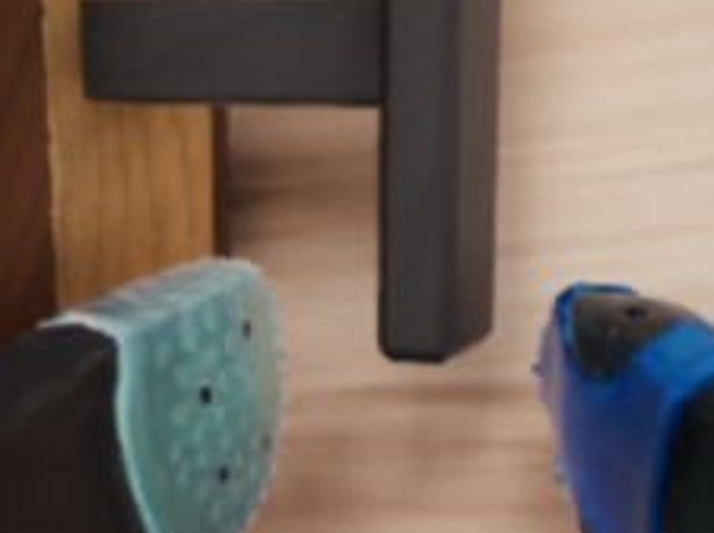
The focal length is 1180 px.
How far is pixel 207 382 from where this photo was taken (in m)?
0.103

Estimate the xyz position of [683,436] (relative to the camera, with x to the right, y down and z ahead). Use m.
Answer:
(0.025, 0.013, 0.087)

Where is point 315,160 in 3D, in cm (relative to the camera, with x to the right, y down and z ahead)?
(-0.5, -1.4, 15.7)

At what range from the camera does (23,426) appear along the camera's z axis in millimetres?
85

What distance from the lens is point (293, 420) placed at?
16.1 centimetres

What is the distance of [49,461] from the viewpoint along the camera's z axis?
0.088 meters

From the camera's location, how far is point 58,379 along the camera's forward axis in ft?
0.289

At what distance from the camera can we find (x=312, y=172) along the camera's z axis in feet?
0.515

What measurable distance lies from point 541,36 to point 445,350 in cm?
4.9

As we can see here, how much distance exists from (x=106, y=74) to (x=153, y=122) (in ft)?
0.050

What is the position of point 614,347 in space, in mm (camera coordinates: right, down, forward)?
(21, 7, 95)

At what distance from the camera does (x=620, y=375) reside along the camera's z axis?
3.71 inches

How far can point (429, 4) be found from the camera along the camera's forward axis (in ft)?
0.365

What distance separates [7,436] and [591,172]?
0.084m

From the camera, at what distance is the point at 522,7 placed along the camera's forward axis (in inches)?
5.74
